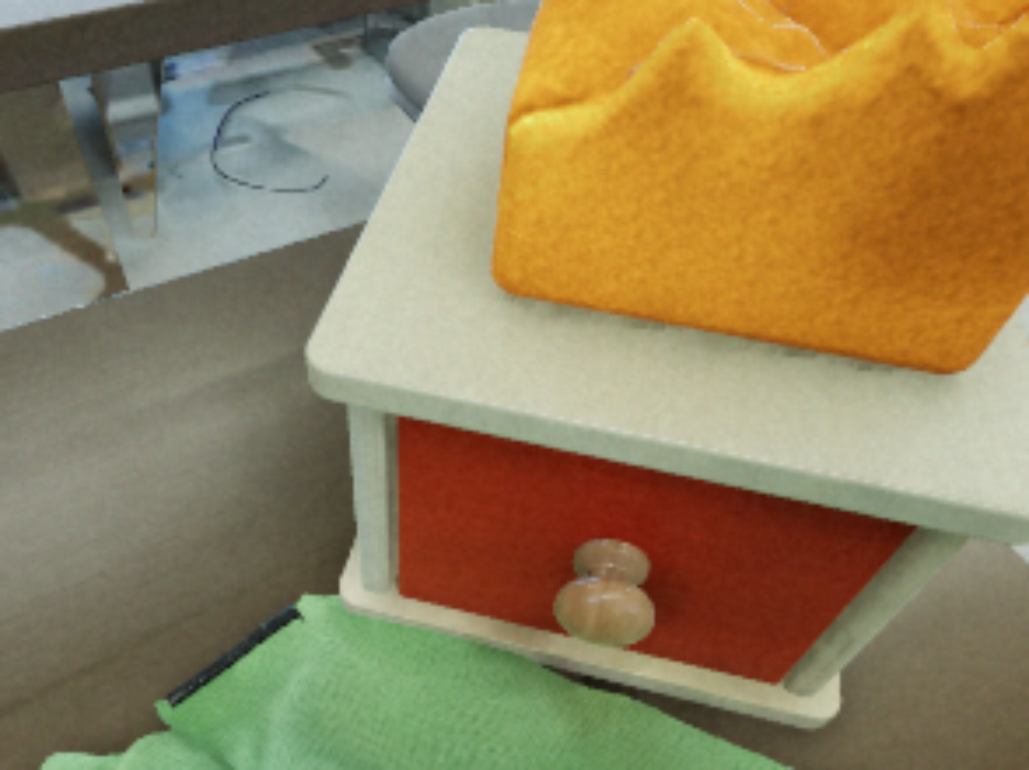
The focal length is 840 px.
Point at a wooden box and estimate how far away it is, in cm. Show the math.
Pixel: (729, 512)
Edges: (343, 271), (920, 588)
Size in pixels = sqrt((920 - 343)^2 + (588 - 271)^2) = 658 px
Actual size ≈ 14.5 cm
Depth = focal length * actual size / size in pixels = 840 * 14.5 / 658 = 18.5 cm
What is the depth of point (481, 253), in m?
0.191
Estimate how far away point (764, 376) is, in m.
0.171
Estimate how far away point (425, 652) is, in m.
0.246
